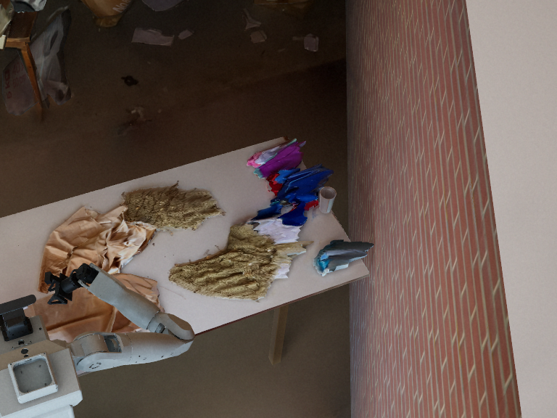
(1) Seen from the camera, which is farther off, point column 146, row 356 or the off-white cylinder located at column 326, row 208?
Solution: off-white cylinder located at column 326, row 208
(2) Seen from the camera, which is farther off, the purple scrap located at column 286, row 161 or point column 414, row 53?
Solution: purple scrap located at column 286, row 161
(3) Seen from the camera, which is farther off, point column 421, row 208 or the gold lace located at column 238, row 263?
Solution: gold lace located at column 238, row 263
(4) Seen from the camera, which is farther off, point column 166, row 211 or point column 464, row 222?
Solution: point column 166, row 211
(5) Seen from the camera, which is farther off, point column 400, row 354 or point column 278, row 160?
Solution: point column 278, row 160
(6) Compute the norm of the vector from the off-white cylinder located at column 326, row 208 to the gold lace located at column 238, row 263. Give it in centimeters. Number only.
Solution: 52
